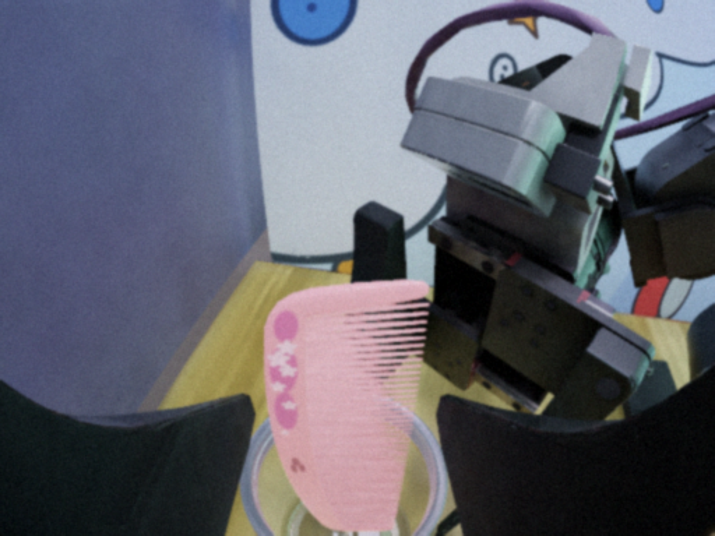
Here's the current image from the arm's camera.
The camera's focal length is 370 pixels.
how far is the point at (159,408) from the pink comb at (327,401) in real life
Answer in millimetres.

229 millimetres

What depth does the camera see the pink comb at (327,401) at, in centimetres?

11.7 centimetres

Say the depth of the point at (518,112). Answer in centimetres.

7.6 centimetres

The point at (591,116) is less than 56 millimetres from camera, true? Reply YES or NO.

NO

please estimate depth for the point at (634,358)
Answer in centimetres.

8.4 centimetres

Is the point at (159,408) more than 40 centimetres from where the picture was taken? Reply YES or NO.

NO

